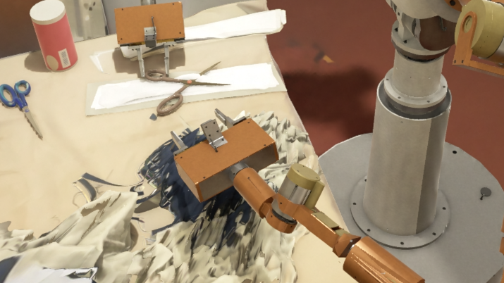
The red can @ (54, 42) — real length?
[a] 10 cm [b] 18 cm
b
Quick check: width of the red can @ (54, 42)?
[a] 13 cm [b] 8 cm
b
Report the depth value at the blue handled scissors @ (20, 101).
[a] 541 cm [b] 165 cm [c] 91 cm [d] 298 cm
b
